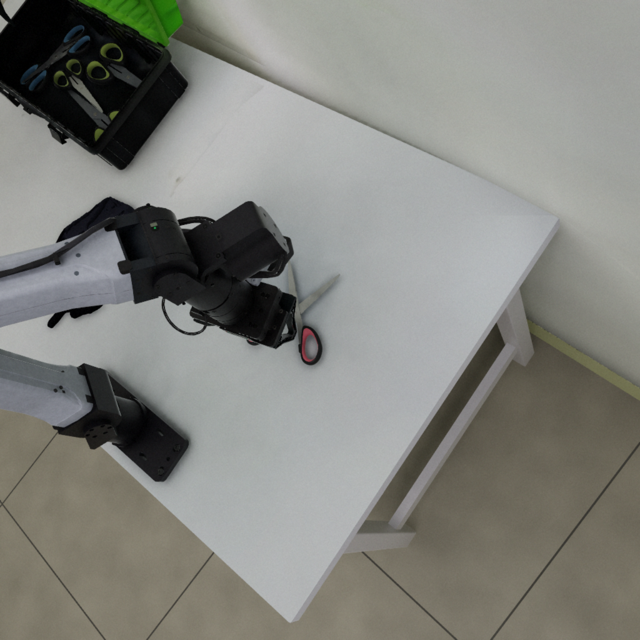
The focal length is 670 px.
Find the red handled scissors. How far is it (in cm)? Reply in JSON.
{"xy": [304, 330], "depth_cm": 89.3}
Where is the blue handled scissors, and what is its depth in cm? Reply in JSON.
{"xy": [46, 74], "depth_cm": 122.1}
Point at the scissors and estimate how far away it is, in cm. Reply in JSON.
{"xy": [70, 33], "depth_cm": 123.0}
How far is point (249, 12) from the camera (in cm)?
91.0
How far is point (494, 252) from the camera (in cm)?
84.3
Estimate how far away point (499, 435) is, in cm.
147.1
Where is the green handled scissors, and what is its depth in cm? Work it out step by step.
Location: (129, 79)
Opposite edges: (91, 81), (127, 62)
Size in pixels = sqrt((127 - 91)**2 + (81 - 62)**2) = 41 px
Physical size ~ 7.4 cm
Depth = focal length * physical size / size in pixels = 670 * 7.4 / 41 = 120.9 cm
